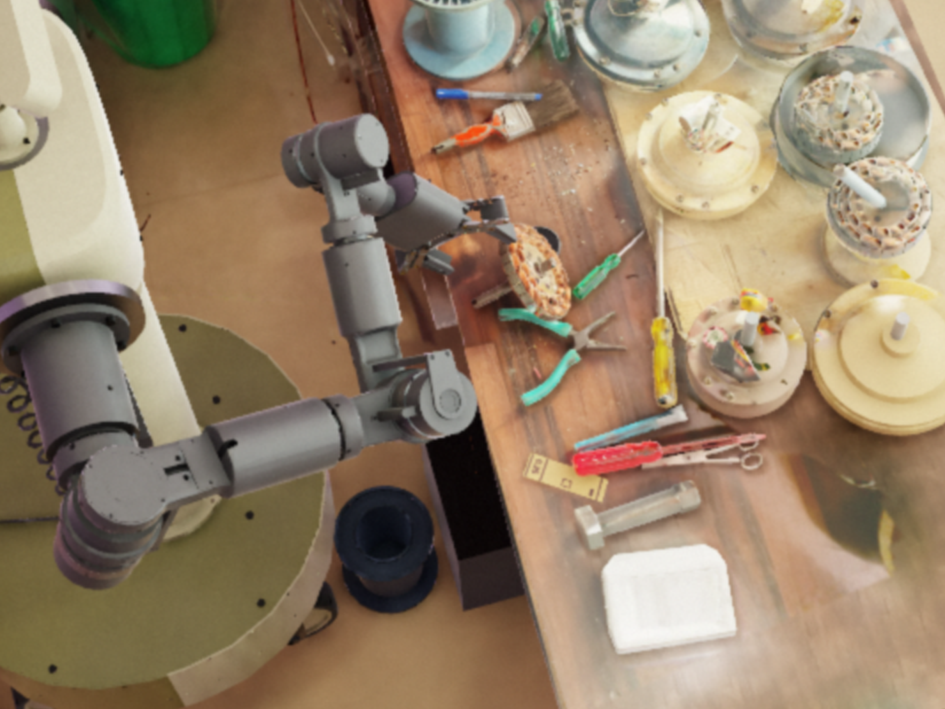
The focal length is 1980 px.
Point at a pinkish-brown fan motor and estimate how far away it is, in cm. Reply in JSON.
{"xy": [738, 353], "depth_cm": 233.1}
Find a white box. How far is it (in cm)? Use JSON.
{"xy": [656, 596], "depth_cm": 228.9}
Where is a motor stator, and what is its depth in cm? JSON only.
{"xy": [864, 217], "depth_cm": 240.7}
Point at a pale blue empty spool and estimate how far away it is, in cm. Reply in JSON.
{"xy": [451, 29], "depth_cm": 260.3}
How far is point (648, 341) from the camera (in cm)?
246.2
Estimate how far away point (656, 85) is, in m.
2.588
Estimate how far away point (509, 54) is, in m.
2.660
